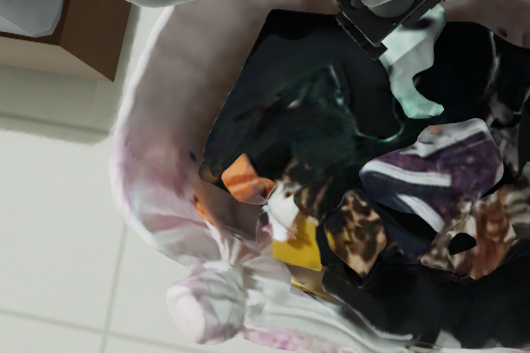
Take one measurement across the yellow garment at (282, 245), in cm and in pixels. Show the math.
Physical size ≈ 10.0 cm
Endpoints: (257, 222), (308, 269)
Size in pixels = sqrt((308 - 257)^2 + (269 - 222)^2) = 69 px
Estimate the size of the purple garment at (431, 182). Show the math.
Physical size ≈ 17.5 cm
Endpoints: (390, 207), (495, 144)
Size in pixels = sqrt((495 - 390)^2 + (207 - 144)^2) = 122 px
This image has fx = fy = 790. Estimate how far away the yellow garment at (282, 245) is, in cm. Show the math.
Depth = focal length * physical size / size in pixels = 790 * 10.0 / 69 = 114.5 cm
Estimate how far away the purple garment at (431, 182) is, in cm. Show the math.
Depth = focal length * physical size / size in pixels = 790 * 17.5 / 122 = 113.3 cm
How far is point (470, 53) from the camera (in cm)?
109.3
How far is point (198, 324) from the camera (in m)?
0.915
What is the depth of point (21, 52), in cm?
175.8
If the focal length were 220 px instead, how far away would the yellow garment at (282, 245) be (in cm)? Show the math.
Depth = focal length * physical size / size in pixels = 220 * 10.0 / 69 = 31.9 cm
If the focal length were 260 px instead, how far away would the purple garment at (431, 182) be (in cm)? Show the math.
Depth = focal length * physical size / size in pixels = 260 * 17.5 / 122 = 37.3 cm
